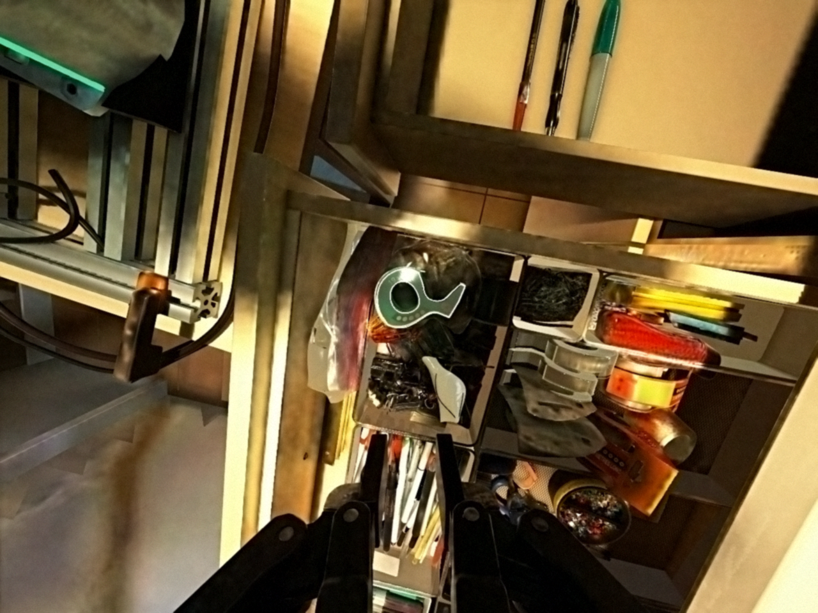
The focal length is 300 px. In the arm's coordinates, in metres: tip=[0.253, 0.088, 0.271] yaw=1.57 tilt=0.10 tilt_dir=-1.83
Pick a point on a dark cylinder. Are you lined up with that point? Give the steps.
Dark cylinder: at (493, 302)
Spot straight below the gripper: (427, 332)
Offset right in the image: about 0.066 m
Offset up in the image: about 0.036 m
Image right, in the arm's axes = (cos(yaw), sin(yaw)) = (cos(1.57), sin(1.57)) = (0.001, 1.000)
Image up, in the arm's axes = (-sin(yaw), cos(yaw)) = (-1.000, 0.001)
Move = offset right * image right + offset up * image up = 0.066 * (0.001, 1.000) + 0.036 * (-1.000, 0.001) = (-0.036, 0.066) m
New position = tip + move = (0.253, 0.088) + (-0.036, 0.066) = (0.217, 0.154) m
Length of the move = sqrt((-0.036)^2 + 0.066^2) = 0.075 m
Lined up (within 0.02 m)? 0.075 >= 0.02, so no
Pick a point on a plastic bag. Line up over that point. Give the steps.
Plastic bag: at (357, 288)
Spot straight below the gripper: (427, 332)
Offset right in the image: about -0.072 m
Offset up in the image: about 0.049 m
Image right, in the arm's axes = (cos(yaw), sin(yaw)) = (cos(1.57), sin(1.57)) = (0.001, 1.000)
Image up, in the arm's axes = (-sin(yaw), cos(yaw)) = (-1.000, 0.001)
Move = offset right * image right + offset up * image up = -0.072 * (0.001, 1.000) + 0.049 * (-1.000, 0.001) = (-0.049, -0.072) m
New position = tip + move = (0.253, 0.088) + (-0.049, -0.072) = (0.204, 0.016) m
Length of the move = sqrt((-0.049)^2 + (-0.072)^2) = 0.087 m
Lined up before moving (within 0.02 m)? 0.087 >= 0.02, so no
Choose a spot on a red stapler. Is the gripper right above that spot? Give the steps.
Red stapler: at (632, 331)
Spot straight below the gripper: (427, 332)
Offset right in the image: about 0.209 m
Offset up in the image: about 0.008 m
Image right, in the arm's axes = (cos(yaw), sin(yaw)) = (cos(1.57), sin(1.57)) = (0.001, 1.000)
Image up, in the arm's axes = (-sin(yaw), cos(yaw)) = (-1.000, 0.001)
Move = offset right * image right + offset up * image up = 0.209 * (0.001, 1.000) + 0.008 * (-1.000, 0.001) = (-0.008, 0.209) m
New position = tip + move = (0.253, 0.088) + (-0.008, 0.209) = (0.245, 0.297) m
Length of the move = sqrt((-0.008)^2 + 0.209^2) = 0.209 m
Lined up (within 0.02 m)? 0.209 >= 0.02, so no
